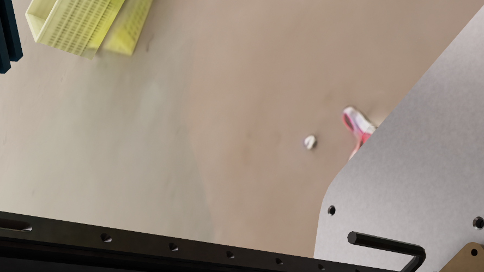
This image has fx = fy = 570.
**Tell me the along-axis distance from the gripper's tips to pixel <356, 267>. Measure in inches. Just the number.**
8.9

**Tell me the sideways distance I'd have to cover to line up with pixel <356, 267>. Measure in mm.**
right: 31

